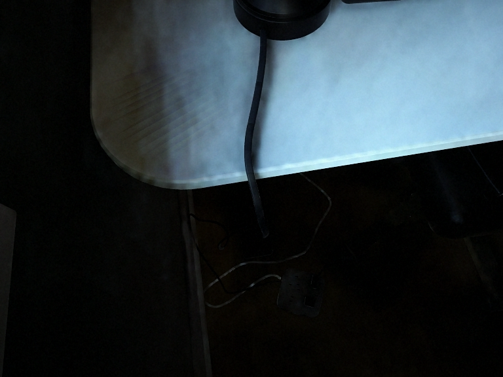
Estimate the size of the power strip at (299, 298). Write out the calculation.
Physical size ≈ 10.6 cm
Endpoints: (296, 314), (306, 271)
Apparent size = √((306 − 296)² + (314 − 271)²) = 44 px
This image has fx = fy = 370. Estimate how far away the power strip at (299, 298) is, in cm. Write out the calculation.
Distance = focal length × physical size ÷ apparent size = 370 × 10.6 ÷ 44 = 89.1 cm
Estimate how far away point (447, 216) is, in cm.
52.2
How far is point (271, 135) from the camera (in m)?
0.280
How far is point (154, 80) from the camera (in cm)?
30.3
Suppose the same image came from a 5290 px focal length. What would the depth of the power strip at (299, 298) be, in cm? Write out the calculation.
Distance = focal length × physical size ÷ apparent size = 5290 × 10.6 ÷ 44 = 1274.4 cm
